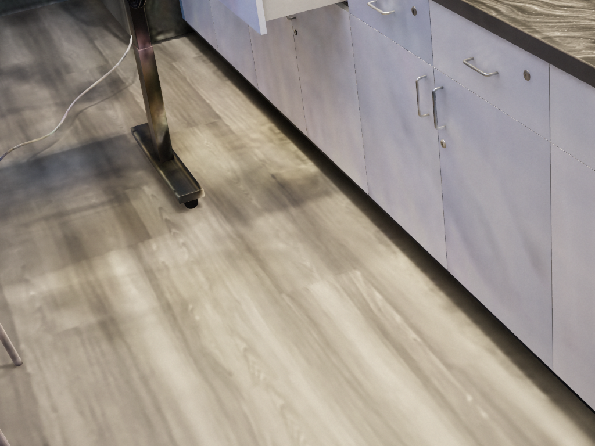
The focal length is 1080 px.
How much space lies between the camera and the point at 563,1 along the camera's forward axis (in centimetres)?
217.4

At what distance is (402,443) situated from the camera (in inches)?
93.92

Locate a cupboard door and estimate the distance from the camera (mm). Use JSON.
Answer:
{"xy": [395, 178], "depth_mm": 2951}

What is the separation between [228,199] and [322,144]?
0.353 metres

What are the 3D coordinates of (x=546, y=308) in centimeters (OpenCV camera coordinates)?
(54.0, 18.6, 233.3)

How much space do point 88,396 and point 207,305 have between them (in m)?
0.446

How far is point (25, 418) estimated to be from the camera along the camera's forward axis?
263.3 cm

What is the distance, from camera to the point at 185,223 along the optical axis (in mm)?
3378

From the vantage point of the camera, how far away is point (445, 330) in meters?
2.724

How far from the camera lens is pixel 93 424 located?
101.65 inches

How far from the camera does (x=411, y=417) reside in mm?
2457

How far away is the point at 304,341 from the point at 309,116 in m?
0.989

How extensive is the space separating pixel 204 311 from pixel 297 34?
97.9 cm

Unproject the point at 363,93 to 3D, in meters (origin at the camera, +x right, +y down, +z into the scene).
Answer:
(0.183, -0.361, 2.989)

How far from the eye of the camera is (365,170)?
10.354 ft

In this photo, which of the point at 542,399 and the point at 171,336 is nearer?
the point at 542,399

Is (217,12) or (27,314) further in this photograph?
(217,12)

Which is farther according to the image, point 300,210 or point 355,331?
point 300,210
